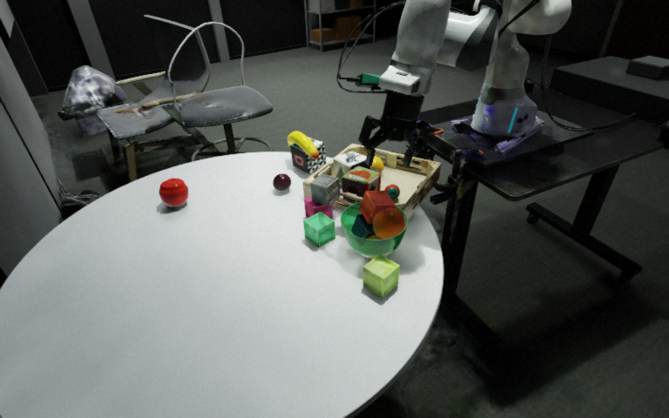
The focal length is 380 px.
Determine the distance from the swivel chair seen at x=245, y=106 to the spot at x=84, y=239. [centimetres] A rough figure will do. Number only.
135
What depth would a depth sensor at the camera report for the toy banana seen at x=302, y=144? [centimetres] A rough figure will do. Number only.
115
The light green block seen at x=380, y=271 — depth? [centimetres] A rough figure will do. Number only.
77
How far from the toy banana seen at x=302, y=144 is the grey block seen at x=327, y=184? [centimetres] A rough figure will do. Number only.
25
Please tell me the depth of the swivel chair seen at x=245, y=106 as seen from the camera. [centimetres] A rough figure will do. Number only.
215
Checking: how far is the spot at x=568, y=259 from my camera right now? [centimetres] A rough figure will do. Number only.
191
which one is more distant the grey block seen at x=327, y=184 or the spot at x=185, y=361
grey block seen at x=327, y=184
